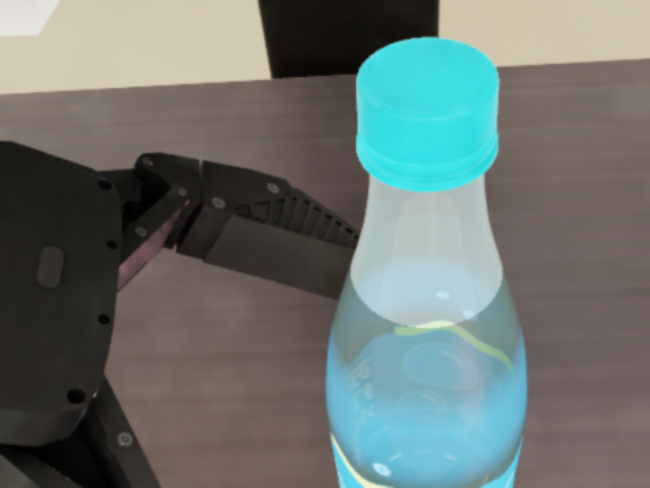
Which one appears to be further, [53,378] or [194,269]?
[194,269]

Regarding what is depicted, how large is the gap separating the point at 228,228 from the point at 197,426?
0.497 ft

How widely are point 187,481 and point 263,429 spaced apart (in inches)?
1.67

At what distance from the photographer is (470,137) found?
0.489ft

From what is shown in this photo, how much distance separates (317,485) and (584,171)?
265 mm

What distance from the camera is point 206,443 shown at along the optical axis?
0.355 m

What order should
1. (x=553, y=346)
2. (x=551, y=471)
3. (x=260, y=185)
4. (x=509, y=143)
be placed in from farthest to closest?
(x=509, y=143), (x=553, y=346), (x=551, y=471), (x=260, y=185)

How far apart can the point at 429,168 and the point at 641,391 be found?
10.01 inches

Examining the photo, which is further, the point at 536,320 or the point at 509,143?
the point at 509,143

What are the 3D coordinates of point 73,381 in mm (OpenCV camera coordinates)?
(-54, 30, 158)

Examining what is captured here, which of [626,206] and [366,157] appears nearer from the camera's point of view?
[366,157]

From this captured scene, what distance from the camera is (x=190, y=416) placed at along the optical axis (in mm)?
367

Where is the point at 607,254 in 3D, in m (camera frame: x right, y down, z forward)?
(0.163, 0.006, 0.412)

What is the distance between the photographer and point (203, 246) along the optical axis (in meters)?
0.255

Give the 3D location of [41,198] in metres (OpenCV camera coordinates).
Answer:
(-0.072, -0.012, 0.189)

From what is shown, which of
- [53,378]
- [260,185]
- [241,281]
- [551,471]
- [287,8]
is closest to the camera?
[53,378]

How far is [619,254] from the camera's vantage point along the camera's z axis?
41.1cm

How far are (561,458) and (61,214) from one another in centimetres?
25.1

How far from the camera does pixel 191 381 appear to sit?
0.381m

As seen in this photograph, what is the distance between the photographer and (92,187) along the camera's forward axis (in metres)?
0.201

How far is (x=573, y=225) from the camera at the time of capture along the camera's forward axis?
1.410 feet

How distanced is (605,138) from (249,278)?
0.842 feet

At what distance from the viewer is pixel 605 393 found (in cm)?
35.1
